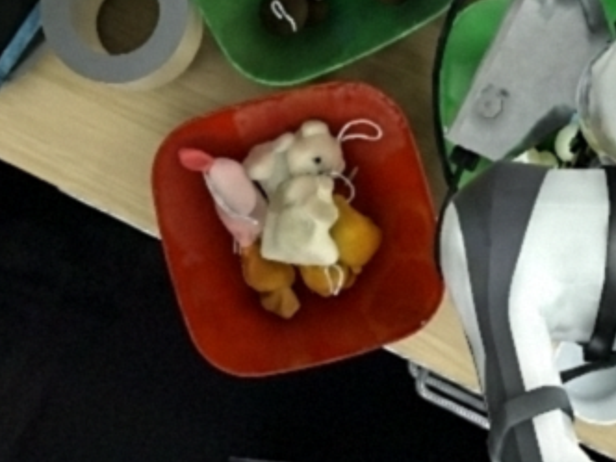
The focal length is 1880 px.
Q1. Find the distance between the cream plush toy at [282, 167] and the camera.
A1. 1.40 metres

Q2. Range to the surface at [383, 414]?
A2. 2.33 metres

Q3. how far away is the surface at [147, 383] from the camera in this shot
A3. 2.33 metres

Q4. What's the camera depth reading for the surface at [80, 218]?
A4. 2.32 metres

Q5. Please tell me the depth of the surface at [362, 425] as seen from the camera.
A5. 2.33 metres

